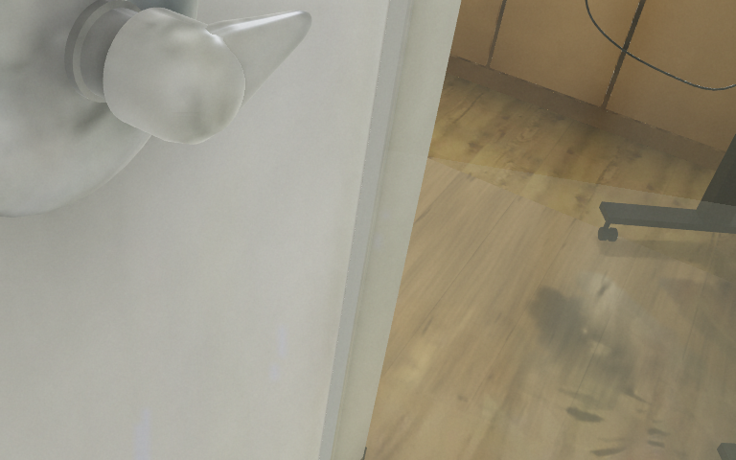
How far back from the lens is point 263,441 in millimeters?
797
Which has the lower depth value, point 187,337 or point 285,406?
point 187,337
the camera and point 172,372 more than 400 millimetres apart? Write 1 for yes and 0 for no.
1
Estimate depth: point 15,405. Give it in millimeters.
411
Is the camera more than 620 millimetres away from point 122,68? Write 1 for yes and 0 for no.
0
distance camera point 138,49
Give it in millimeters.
294
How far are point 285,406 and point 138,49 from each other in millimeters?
584
